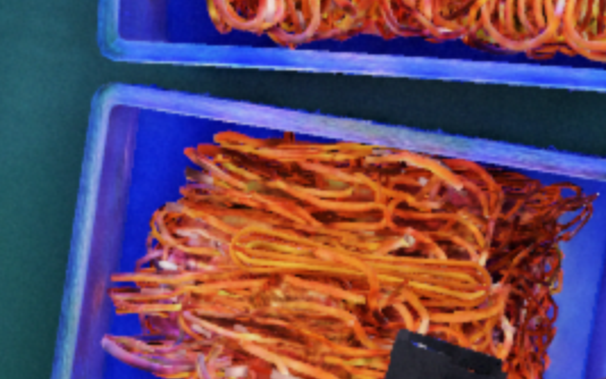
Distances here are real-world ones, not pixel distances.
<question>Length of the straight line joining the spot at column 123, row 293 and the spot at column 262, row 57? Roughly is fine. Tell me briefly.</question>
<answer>It comes to 0.2 meters.</answer>
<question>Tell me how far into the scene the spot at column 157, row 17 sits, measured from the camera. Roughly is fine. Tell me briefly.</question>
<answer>Estimated at 1.4 meters.</answer>
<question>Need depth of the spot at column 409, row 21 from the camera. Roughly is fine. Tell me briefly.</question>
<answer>Estimated at 1.3 meters.</answer>
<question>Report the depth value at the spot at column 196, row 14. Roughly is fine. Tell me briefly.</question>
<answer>Roughly 1.4 meters from the viewpoint.</answer>
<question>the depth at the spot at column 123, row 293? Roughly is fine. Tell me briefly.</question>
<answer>Maybe 1.3 meters.</answer>
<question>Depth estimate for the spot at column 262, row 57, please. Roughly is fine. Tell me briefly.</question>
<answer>About 1.3 meters from the camera.</answer>
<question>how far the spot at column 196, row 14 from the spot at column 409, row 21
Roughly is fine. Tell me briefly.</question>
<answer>About 0.2 meters apart.</answer>
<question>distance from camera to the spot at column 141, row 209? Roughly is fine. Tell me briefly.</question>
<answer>About 1.4 meters.</answer>
